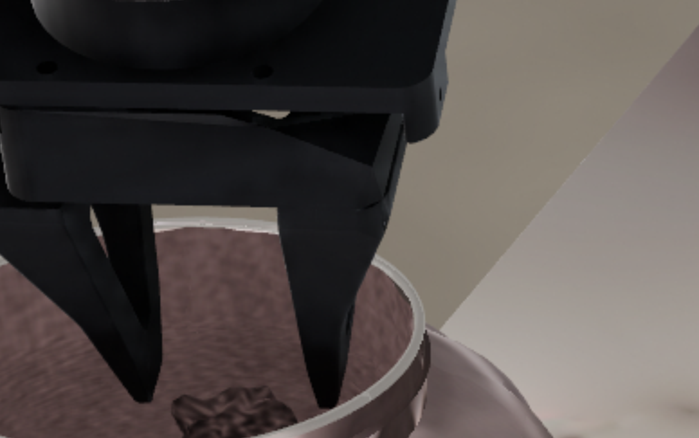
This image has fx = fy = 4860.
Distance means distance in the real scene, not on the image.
The Euclidean distance from pixel (220, 323) to pixel (382, 224) measures 4.4 in.
The depth of pixel (258, 368) is 39.3 in.
Along the camera's viewing axis, pixel (220, 323) is 39.3 in out.
